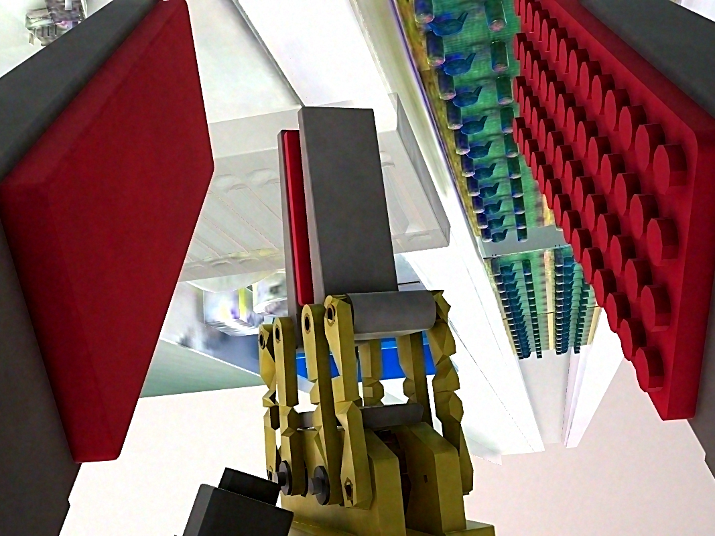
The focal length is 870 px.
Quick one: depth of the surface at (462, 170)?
434 mm
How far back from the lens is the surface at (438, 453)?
223 mm
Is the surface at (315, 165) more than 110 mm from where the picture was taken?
yes
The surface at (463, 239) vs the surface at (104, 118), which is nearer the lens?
the surface at (104, 118)
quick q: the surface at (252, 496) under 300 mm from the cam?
yes
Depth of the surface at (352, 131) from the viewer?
262 mm
